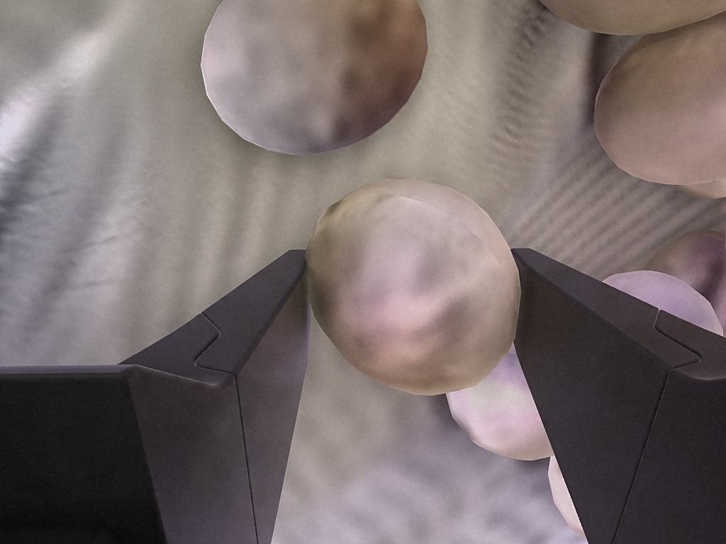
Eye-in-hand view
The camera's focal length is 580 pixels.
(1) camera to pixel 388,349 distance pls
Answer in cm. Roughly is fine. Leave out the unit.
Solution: 10
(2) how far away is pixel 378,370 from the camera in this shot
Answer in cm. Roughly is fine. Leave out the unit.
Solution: 10
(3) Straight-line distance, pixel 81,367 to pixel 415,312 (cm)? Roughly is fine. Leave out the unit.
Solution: 6
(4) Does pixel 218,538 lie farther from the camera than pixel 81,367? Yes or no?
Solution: yes
